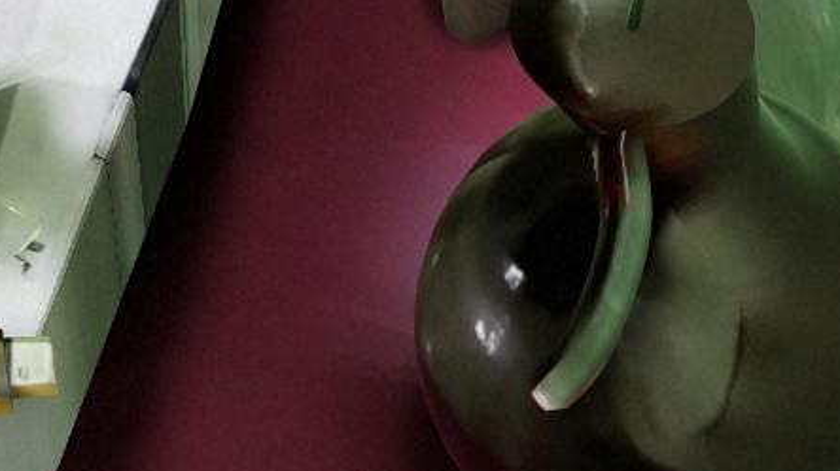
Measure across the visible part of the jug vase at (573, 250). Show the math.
Real size ≈ 16.8 cm
Edge pixels: (414, 329), (824, 127)
Apparent size = √((824 − 414)² + (329 − 127)²) = 457 px
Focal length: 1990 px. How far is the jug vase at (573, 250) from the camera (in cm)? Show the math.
Depth = focal length × real size ÷ apparent size = 1990 × 16.8 ÷ 457 = 73.2 cm
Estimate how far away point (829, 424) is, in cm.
71.2
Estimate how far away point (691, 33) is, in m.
0.649
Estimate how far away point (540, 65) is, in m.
0.644
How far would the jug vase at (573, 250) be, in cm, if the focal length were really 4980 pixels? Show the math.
Depth = focal length × real size ÷ apparent size = 4980 × 16.8 ÷ 457 = 183.1 cm
